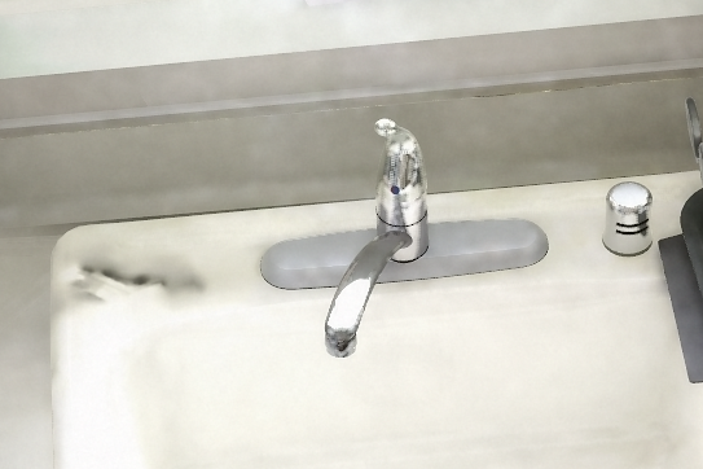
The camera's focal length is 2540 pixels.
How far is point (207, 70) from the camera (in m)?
2.271
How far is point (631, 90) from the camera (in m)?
2.295
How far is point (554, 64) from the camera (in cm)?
229.3
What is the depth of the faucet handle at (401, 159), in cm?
220.1
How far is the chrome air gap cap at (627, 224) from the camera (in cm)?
226.9
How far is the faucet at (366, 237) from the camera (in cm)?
228.1
